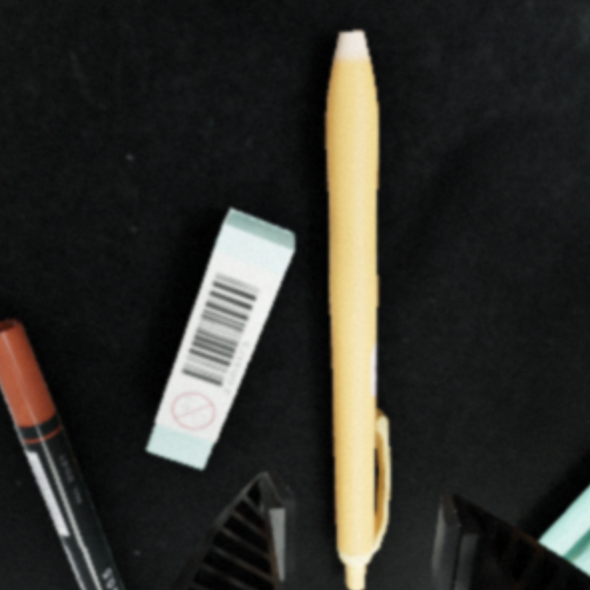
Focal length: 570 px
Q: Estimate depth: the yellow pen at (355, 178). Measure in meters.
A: Around 0.111 m.
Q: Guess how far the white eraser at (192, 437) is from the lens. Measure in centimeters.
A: Around 13.5 cm.
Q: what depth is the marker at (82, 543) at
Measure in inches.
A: Around 6.1 in.
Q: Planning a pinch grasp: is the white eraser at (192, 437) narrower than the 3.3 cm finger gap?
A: Yes.
